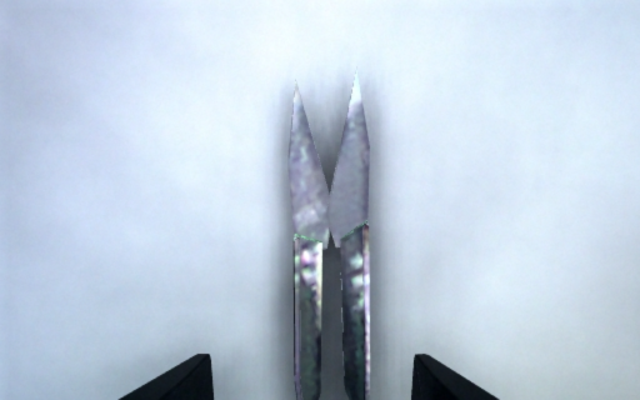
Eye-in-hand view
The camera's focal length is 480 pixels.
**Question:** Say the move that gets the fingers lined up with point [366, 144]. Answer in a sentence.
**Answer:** The planar move that aligns the end effector with point [366, 144] is 1 centimetre right and 5 centimetres up.

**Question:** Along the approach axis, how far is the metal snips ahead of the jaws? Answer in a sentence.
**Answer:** To be level with the metal snips, the gripper must still advance 2 centimetres.

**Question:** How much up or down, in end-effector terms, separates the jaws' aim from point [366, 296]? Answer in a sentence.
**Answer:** To line the gripper up with point [366, 296] in its own frame, it must move 1 centimetre up.

